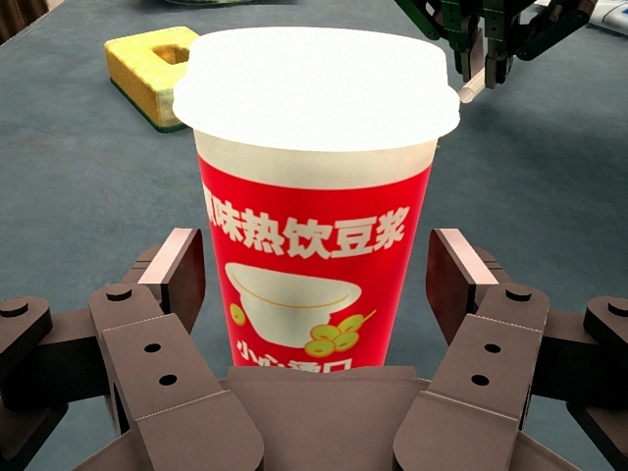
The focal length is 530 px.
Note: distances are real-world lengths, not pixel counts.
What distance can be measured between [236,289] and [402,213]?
0.174 ft

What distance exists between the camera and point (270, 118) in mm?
118

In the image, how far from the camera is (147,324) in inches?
3.47

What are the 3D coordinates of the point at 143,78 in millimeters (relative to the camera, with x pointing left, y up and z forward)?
(117, 107, 364)

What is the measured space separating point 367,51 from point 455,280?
0.066 metres

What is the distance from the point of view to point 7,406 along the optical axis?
0.104 meters

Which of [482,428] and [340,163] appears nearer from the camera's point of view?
[482,428]

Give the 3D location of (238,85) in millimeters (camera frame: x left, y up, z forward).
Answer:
(17, 34, 121)

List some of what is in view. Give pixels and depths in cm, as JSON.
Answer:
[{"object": "long thin tube", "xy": [465, 93], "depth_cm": 38.2}]

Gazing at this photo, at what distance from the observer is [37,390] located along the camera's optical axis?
10.3 cm

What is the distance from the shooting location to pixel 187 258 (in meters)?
0.134

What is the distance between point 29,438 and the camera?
0.098 meters

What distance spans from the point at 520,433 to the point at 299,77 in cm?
8.1

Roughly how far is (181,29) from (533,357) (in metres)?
0.428

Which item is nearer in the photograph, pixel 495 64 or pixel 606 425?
pixel 606 425

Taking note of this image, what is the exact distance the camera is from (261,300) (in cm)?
15.1

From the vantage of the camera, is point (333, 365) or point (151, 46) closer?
point (333, 365)

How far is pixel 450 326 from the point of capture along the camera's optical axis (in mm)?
130
